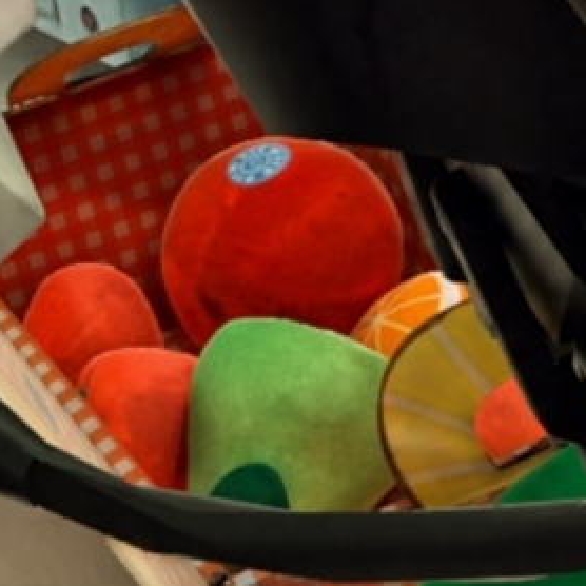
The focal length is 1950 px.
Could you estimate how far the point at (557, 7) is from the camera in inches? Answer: about 9.2 inches
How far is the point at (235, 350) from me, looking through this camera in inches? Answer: about 22.5 inches
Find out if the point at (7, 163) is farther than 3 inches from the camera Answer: yes
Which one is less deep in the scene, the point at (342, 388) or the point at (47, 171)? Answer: the point at (342, 388)
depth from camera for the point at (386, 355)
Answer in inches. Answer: about 23.7 inches
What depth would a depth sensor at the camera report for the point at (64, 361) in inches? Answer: about 24.7 inches
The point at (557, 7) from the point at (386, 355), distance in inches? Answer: about 14.7 inches
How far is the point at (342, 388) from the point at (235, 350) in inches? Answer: about 1.4 inches
